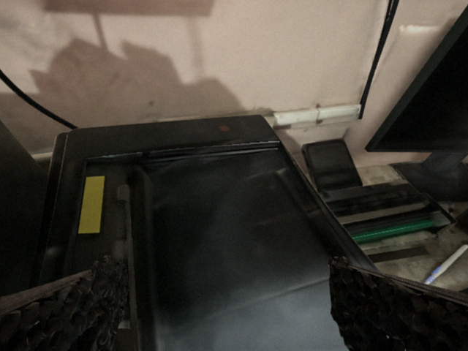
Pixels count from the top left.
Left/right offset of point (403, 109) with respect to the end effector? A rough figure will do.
Something like 0.29 meters to the right.
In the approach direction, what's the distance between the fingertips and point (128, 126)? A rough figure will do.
That'd be 0.23 meters.
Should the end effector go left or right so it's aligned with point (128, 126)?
Left, I think.
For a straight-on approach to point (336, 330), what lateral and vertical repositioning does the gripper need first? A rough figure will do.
The move is 0.08 meters to the right and 0.08 meters down.
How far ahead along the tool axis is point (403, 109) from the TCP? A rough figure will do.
0.30 meters from the fingertips.
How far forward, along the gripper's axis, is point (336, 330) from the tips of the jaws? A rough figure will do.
Something like 0.06 meters.
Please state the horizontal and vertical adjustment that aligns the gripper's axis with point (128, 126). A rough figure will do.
The sideways and vertical offset from the gripper's axis to point (128, 126) is 0.11 meters to the left and 0.06 meters up.
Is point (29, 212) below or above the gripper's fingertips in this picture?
Point (29, 212) appears above the gripper's fingertips in the picture.
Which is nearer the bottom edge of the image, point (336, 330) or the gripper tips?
Point (336, 330) is nearer the bottom of the image than the gripper tips.
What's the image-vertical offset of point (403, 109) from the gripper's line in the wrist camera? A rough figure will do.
Point (403, 109) is 0.08 meters up.
